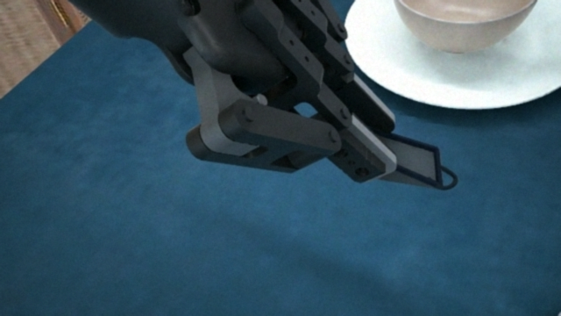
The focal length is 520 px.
From the camera, the point at (154, 120) is more distant than the point at (142, 214) by 64 mm.
The point at (313, 11) has a depth from the camera of 221 mm.
The point at (451, 213) sits 356 mm from the camera.
Relative to the camera, the point at (283, 175) sits at a depth of 398 mm.
